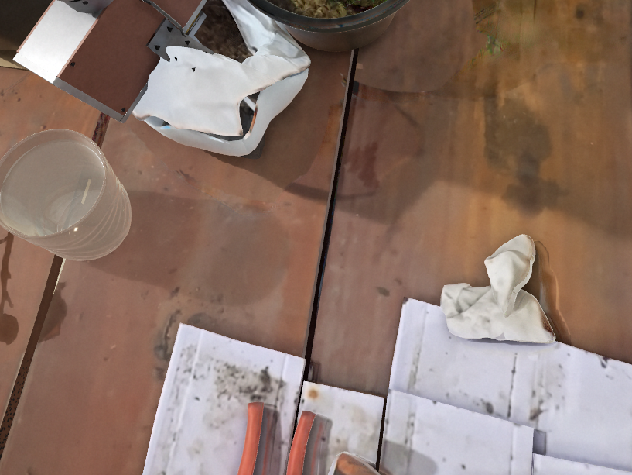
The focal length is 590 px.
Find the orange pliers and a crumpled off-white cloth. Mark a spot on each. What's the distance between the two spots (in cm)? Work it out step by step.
Orange pliers: at (249, 452), depth ≈ 47.9 cm
Crumpled off-white cloth: at (476, 311), depth ≈ 51.2 cm
Difference across the image ≈ 21.7 cm
Depth difference = 51.2 - 47.9 = 3.3 cm
Straight-line distance = √(difference across the image² + depth difference²) = √(21.7² + 3.3²) = 21.9 cm
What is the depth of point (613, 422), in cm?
49.5
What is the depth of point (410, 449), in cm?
48.0
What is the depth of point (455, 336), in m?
0.520
